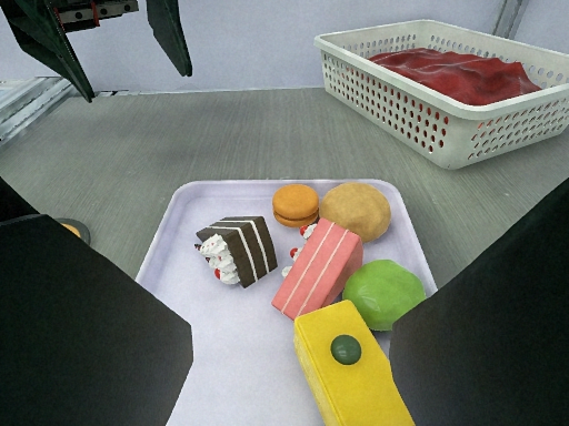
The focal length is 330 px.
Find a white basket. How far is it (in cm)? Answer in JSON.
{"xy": [465, 114], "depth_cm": 28.6}
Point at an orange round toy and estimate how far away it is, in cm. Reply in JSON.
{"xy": [298, 208], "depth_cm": 26.7}
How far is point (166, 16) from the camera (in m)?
0.26
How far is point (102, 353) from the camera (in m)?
0.05
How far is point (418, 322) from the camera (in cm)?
7.1
